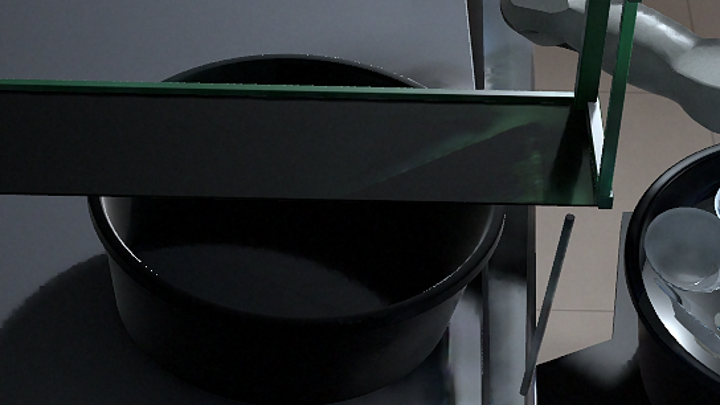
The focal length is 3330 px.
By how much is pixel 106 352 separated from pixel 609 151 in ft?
2.60

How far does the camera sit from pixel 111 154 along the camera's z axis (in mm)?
4078

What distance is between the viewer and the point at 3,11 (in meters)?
4.95

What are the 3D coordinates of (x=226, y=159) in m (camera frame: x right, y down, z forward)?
(-0.163, -0.053, 4.083)

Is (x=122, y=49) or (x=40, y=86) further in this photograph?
(x=122, y=49)

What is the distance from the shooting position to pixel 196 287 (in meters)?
4.50

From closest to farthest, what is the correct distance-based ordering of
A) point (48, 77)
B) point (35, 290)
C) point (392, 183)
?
1. point (392, 183)
2. point (35, 290)
3. point (48, 77)

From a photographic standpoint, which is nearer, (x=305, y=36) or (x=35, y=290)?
(x=35, y=290)

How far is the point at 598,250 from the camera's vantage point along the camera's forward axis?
583.4cm

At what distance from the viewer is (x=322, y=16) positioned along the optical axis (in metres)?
4.98

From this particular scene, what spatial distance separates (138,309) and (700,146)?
6.470 ft

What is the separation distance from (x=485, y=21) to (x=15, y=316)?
0.91 m

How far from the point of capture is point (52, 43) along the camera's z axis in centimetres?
489.5

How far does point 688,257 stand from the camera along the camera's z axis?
4597 mm

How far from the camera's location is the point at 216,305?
419.4cm

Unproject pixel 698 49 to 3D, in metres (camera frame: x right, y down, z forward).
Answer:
(0.449, -0.203, 4.422)

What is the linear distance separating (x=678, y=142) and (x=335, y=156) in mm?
2068
